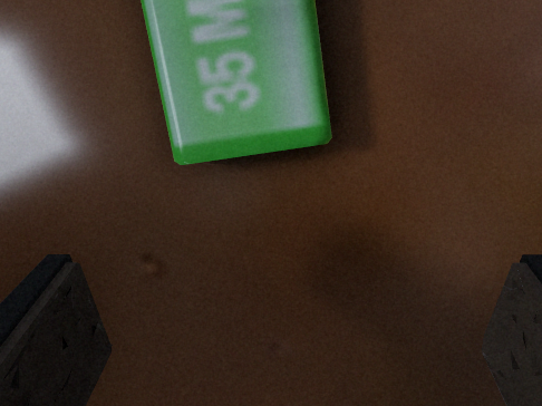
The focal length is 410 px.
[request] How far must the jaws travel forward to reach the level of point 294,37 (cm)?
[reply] Approx. 6.1 cm.
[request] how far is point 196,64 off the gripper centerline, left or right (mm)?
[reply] Should be 28 mm to the left.
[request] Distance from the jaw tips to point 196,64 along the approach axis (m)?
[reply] Roughly 0.058 m ahead of the tips.
